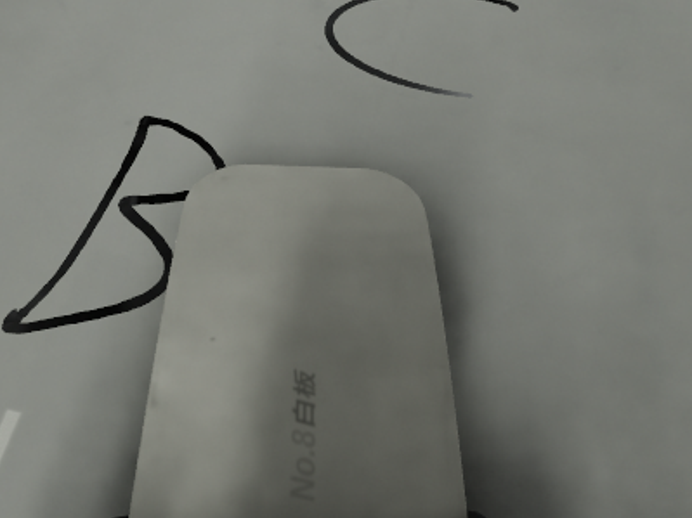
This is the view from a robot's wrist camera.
Question: Range to point x=477, y=447?
Answer: 109 mm

Question: Range to point x=99, y=78?
Answer: 137 mm

Question: Range to the white eraser at x=351, y=442?
Answer: 75 mm

Question: Range to point x=550, y=378?
Answer: 119 mm

Question: Range to point x=65, y=167?
Answer: 121 mm

Question: Range to point x=352, y=312?
Answer: 86 mm

Question: What's the depth of point x=176, y=449 in this frame?
Answer: 70 mm

